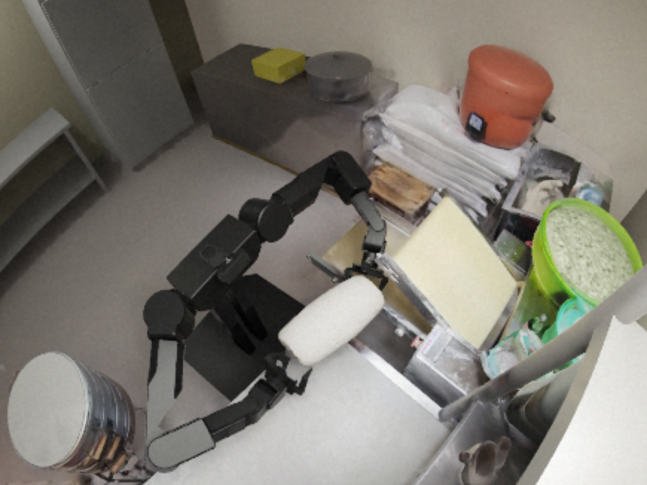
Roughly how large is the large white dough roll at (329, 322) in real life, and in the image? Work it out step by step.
Real size ~ 32.8 cm
Edge pixels: (290, 352), (376, 287)
Size in the image = sqrt((376 - 290)**2 + (352 - 287)**2) = 108 px
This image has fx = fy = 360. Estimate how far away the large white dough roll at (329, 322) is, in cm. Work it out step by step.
Distance = focal length * real size / size in the image = 360 * 32.8 / 108 = 109.3 cm
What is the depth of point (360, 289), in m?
1.066
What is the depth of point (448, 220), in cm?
104.3
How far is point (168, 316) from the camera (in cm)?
87.7
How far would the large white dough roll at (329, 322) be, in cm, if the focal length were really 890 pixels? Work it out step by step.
Distance = focal length * real size / size in the image = 890 * 32.8 / 108 = 270.3 cm
